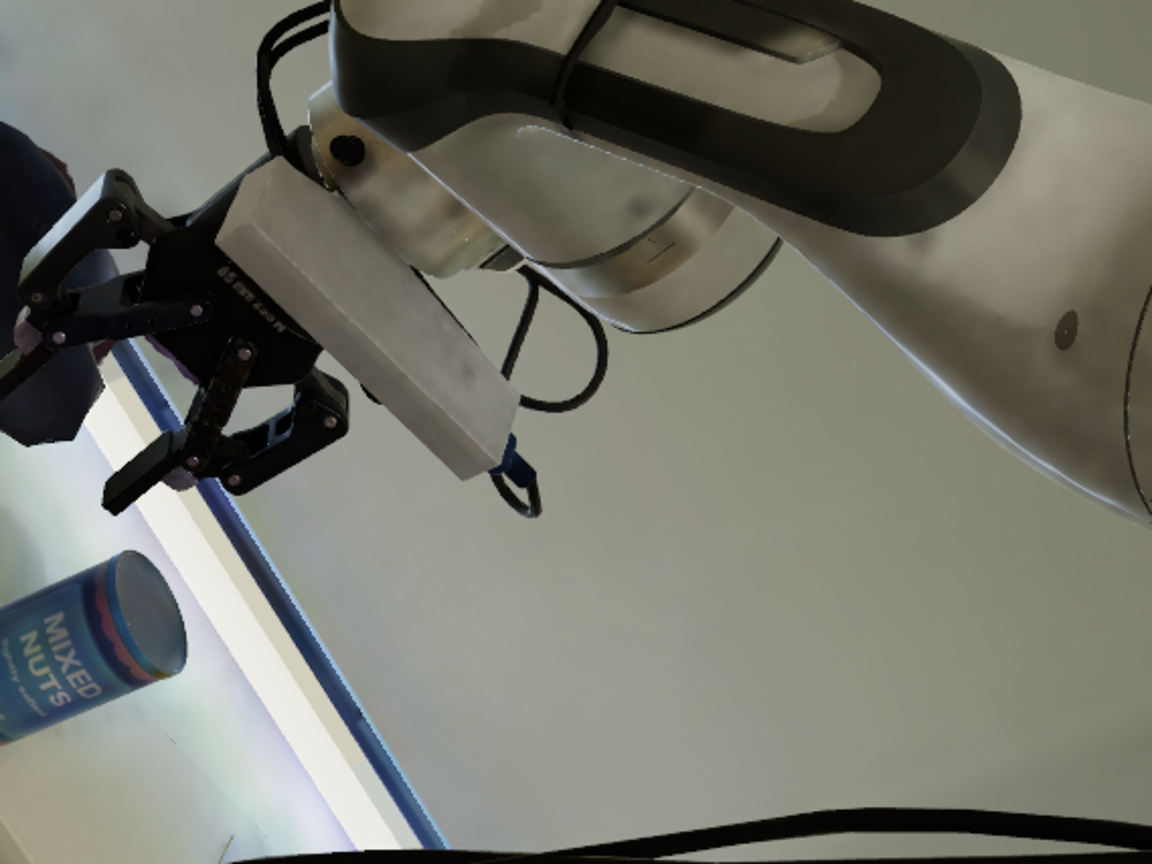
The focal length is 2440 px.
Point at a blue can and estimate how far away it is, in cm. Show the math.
Pixel: (37, 672)
Endpoints: (36, 591), (86, 711)
Apparent span = sqrt((86 - 36)**2 + (711 - 591)**2) = 130 px
Real span ~ 7.1 cm
Depth = focal length * real span / apparent span = 2440 * 7.1 / 130 = 133.3 cm
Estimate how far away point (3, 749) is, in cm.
135.6
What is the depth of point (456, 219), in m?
0.896
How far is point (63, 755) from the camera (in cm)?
141.7
